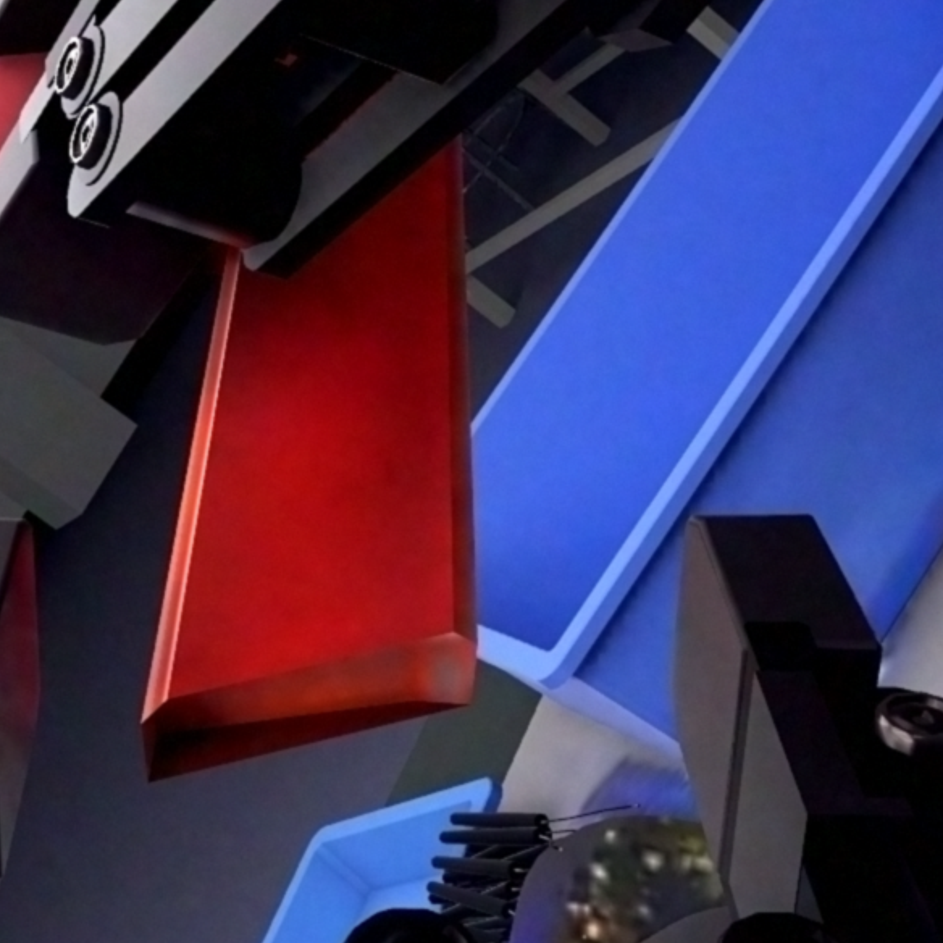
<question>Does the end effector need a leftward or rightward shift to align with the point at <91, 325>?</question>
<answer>left</answer>
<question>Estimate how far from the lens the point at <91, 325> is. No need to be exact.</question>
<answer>7 inches</answer>
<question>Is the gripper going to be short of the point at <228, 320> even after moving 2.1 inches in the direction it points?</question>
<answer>no</answer>
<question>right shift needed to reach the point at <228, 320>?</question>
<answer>no</answer>
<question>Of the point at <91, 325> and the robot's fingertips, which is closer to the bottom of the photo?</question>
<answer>the robot's fingertips</answer>
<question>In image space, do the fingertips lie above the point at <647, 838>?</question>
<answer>yes</answer>
